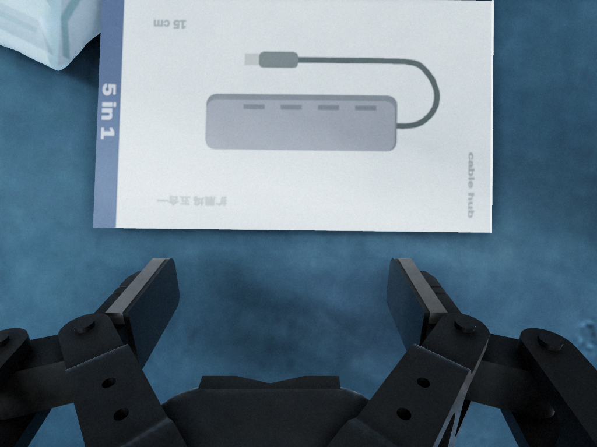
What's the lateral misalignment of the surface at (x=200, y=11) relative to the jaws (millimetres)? Left: 40 millimeters
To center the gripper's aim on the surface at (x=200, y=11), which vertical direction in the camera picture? Up
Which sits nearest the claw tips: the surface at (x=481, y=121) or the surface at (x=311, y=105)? The surface at (x=311, y=105)
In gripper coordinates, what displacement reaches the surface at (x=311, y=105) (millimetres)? Right: 12 millimeters, then up: 64 millimeters, then forward: 45 millimeters
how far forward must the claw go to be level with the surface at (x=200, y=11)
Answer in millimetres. About 63 millimeters
